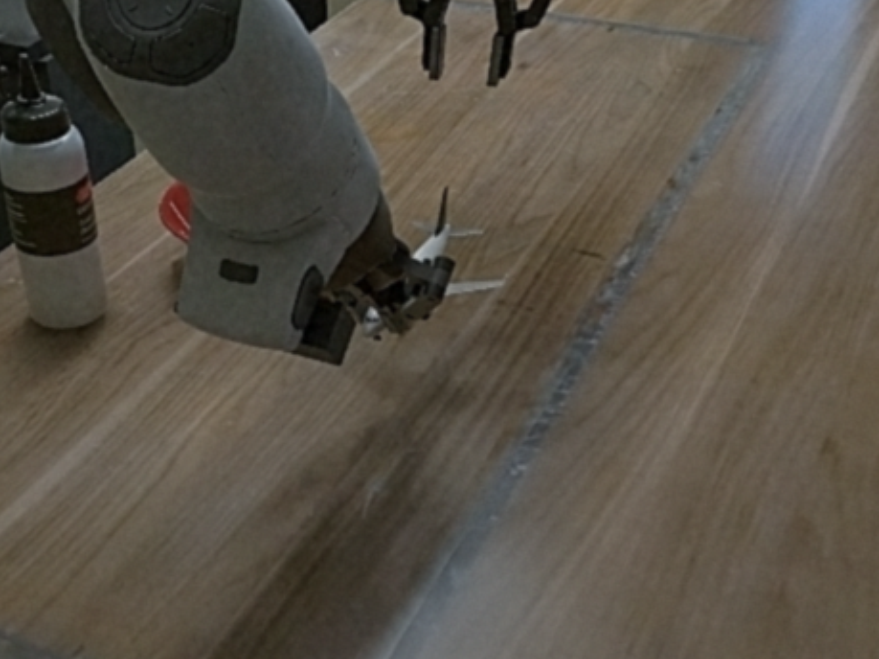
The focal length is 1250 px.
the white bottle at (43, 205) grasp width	6.0 centimeters
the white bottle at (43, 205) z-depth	87.0 centimeters
